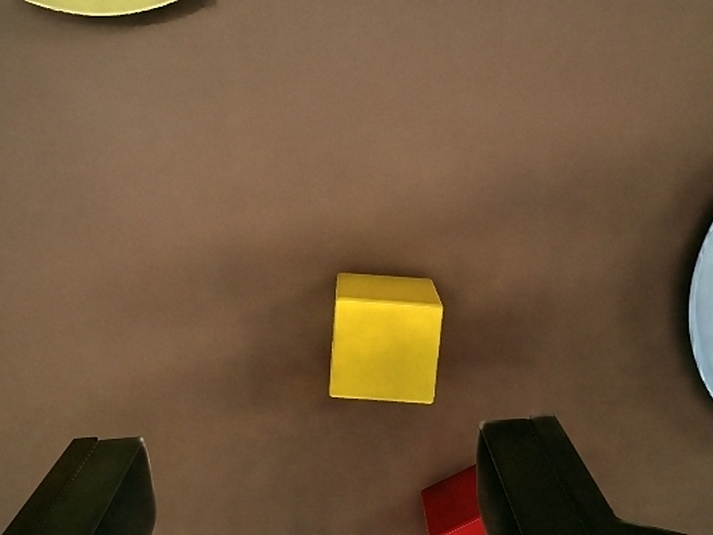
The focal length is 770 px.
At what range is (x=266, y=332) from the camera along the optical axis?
40.3cm

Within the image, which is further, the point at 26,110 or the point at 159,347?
the point at 159,347

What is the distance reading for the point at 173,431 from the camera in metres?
0.416

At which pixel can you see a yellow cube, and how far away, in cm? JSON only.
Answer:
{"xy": [389, 363], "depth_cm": 35.6}

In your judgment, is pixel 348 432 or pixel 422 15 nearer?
pixel 422 15

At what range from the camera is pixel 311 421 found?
415 mm

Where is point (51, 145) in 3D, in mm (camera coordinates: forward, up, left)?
(378, 61, 152)

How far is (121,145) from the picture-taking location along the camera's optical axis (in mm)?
379

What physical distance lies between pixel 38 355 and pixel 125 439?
27.5cm

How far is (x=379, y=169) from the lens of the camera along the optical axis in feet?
1.259

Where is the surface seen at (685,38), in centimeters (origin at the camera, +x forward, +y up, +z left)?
(37.1, 11.0, -15.8)

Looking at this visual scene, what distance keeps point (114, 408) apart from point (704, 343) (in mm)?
313

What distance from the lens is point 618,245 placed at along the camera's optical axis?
39.5 centimetres

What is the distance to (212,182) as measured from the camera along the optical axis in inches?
15.12

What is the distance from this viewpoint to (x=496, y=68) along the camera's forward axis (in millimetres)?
373

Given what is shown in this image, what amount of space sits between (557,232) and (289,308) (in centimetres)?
14.3

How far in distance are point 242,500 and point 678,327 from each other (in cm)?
25.4
